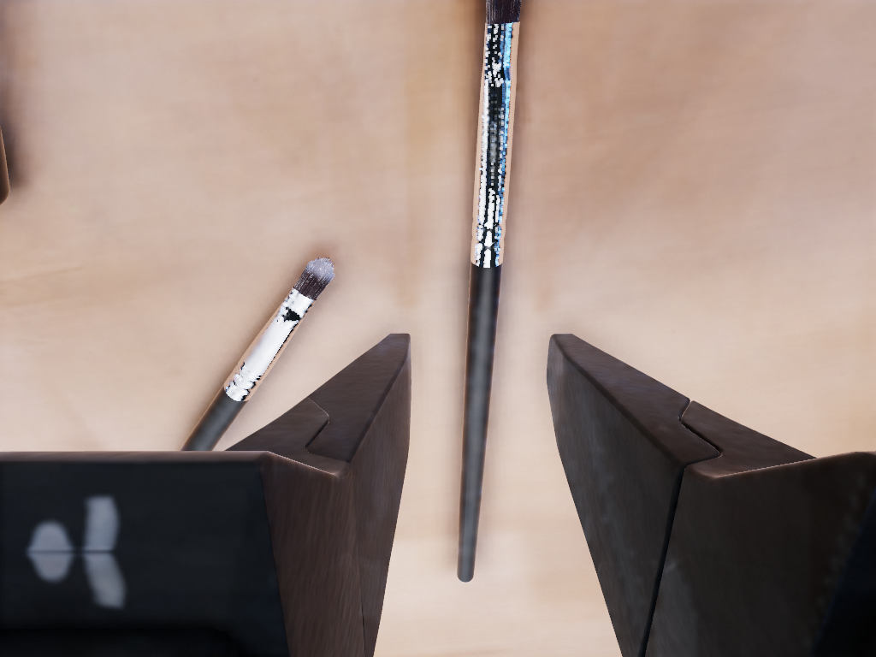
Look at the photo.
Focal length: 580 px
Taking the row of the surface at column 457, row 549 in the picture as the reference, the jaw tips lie above it.
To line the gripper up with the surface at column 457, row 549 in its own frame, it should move 0.3 centimetres left and 7.4 centimetres down.
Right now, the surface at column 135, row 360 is 7.4 centimetres from the gripper tips.
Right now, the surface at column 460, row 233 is 2.4 centimetres from the gripper tips.
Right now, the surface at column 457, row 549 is 7.8 centimetres from the gripper tips.
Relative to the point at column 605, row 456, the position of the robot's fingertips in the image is higher.
